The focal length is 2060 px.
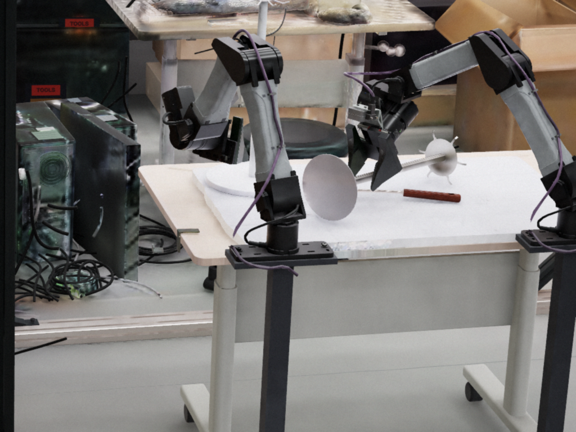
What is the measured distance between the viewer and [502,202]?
4500 millimetres

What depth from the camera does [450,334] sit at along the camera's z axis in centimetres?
544.3

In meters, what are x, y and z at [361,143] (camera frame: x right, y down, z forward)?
(0.157, -0.154, 4.408)

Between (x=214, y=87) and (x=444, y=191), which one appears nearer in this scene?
(x=214, y=87)

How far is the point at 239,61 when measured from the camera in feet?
13.181

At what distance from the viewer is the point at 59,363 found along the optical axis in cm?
515.0

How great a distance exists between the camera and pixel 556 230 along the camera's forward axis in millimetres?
4233

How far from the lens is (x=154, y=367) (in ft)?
16.909

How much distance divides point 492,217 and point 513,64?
14.58 inches

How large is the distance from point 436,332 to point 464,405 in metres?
0.449

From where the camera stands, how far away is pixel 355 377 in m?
5.159

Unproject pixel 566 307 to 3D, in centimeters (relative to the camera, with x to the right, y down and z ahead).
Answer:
(57.8, 19.1, 427.9)

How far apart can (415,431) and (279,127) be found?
1.145m

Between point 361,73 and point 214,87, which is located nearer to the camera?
point 214,87

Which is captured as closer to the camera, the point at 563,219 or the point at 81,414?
the point at 563,219

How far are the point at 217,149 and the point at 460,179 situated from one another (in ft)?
1.980

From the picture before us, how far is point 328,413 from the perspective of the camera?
4.959 meters
